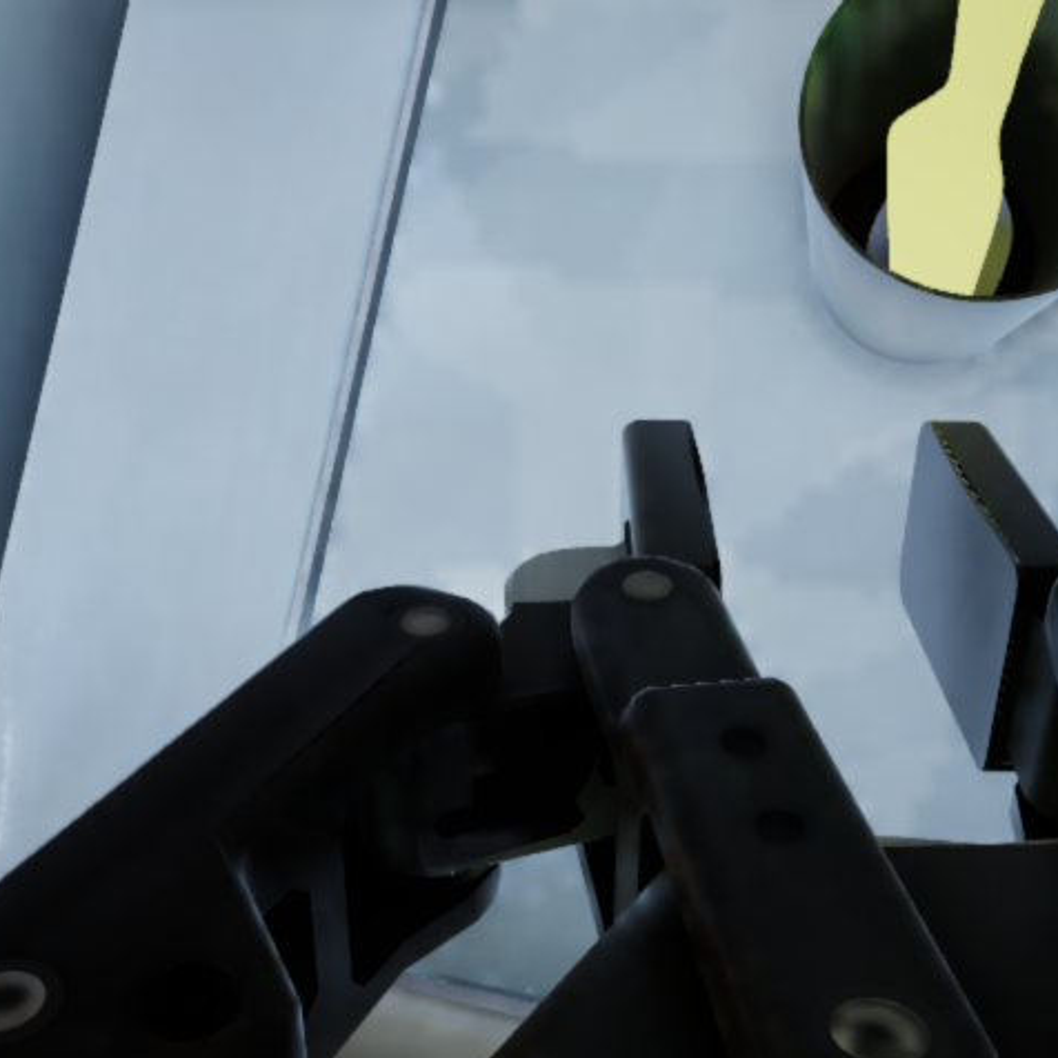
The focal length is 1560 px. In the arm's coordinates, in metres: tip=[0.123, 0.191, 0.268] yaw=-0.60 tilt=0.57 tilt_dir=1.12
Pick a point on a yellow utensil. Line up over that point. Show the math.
Yellow utensil: pixel (954, 207)
Where the gripper would land: (719, 622)
Error right in the image ≈ 0.052 m
Error up in the image ≈ 0.092 m
Image right, in the arm's axes = (cos(yaw), sin(yaw)) = (cos(-0.60), sin(-0.60)) = (0.825, -0.565)
Image up, in the arm's axes = (-sin(yaw), cos(yaw)) = (0.565, 0.825)
Move = error right × image right + error up × image up = 0.052 × (0.825, -0.565) + 0.092 × (0.565, 0.825) = (0.095, 0.047) m
Goal = tip + move = (0.123, 0.191) + (0.095, 0.047) = (0.218, 0.238) m
Distance to move = √(0.095² + 0.047²) = 0.106 m
Lined up already (within 0.02 m)? 0.106 ≥ 0.02, so no
